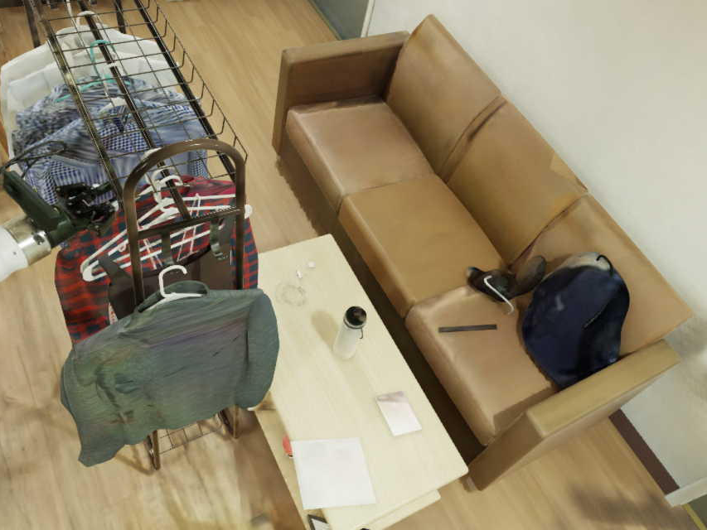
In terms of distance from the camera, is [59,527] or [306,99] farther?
[306,99]

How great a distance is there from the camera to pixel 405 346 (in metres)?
2.579

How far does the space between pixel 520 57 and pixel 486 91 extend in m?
0.198

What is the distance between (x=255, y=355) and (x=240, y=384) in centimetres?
19.0

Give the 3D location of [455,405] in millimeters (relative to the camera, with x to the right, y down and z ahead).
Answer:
(388, 534, 2356)

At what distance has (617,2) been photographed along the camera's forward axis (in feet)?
7.117

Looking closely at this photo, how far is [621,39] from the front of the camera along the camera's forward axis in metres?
2.200

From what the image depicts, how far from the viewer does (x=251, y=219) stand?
10.101 feet

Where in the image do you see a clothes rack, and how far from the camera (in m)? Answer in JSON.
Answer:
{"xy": [133, 178], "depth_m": 1.040}

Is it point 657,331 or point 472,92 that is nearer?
point 657,331

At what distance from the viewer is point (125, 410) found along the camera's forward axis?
1.580m

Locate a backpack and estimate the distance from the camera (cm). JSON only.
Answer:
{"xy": [567, 345], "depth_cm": 222.3}

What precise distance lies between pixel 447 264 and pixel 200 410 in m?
1.193

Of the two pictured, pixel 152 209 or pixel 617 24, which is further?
pixel 617 24

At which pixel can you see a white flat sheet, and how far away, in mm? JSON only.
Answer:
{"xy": [322, 480], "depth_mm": 1942}

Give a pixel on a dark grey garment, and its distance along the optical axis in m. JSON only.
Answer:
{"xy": [162, 364], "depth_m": 1.486}

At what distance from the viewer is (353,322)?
2.010 m

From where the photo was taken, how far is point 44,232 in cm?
117.1

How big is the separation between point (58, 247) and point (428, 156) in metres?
1.725

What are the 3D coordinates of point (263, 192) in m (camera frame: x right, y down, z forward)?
(-0.462, -0.371, 3.196)

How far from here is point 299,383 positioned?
2.121 metres
